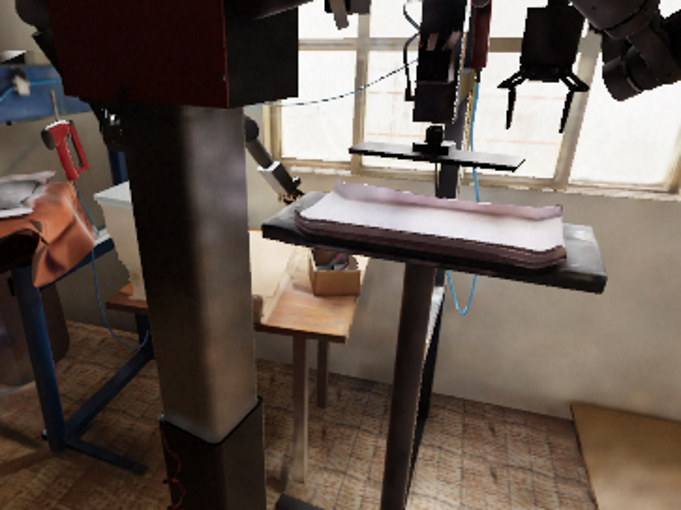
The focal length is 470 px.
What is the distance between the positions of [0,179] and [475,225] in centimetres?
155.1

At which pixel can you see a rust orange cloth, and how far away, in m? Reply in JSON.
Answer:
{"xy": [53, 210], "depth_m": 1.273}

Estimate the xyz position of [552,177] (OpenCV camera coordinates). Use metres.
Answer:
(0.739, -0.274, 1.758)

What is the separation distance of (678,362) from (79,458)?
227.8 cm

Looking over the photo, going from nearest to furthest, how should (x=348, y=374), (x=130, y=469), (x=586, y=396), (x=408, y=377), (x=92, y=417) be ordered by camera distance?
(x=408, y=377)
(x=130, y=469)
(x=92, y=417)
(x=586, y=396)
(x=348, y=374)

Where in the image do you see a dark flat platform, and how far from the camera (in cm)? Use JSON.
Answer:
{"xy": [578, 267], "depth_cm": 90.0}

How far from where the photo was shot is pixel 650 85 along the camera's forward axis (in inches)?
28.27

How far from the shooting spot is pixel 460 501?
5.473ft

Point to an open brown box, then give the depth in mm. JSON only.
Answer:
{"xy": [346, 278], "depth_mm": 1412}

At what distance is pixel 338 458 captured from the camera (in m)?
1.80

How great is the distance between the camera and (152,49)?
22.74 inches

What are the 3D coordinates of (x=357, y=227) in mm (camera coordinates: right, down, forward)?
(30, -56, 1000)

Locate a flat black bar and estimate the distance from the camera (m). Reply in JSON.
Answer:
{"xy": [424, 150], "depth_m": 1.003}

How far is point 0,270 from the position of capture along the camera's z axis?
1347 mm

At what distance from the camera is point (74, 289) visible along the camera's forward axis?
245.7 cm

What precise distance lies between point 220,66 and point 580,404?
2048mm

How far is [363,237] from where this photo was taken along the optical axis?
39.91 inches

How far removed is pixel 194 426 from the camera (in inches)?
33.66

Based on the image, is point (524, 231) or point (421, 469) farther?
point (421, 469)

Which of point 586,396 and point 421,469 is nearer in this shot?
point 421,469

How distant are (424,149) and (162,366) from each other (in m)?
0.67
